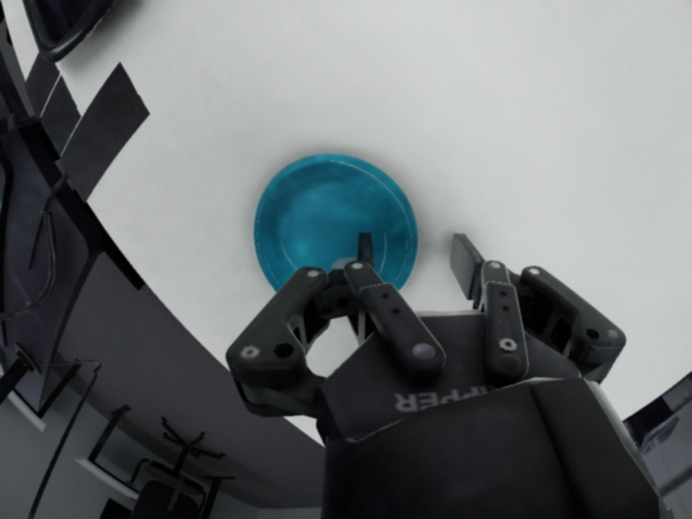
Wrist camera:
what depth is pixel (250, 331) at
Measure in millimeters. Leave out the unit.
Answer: 90
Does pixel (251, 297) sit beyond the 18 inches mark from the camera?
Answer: no
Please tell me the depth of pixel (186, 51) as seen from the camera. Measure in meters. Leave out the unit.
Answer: 0.130
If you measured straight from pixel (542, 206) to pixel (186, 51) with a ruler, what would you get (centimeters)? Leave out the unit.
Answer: 23.3
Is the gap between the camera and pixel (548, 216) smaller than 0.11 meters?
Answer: no
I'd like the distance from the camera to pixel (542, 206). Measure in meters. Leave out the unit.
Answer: 0.156
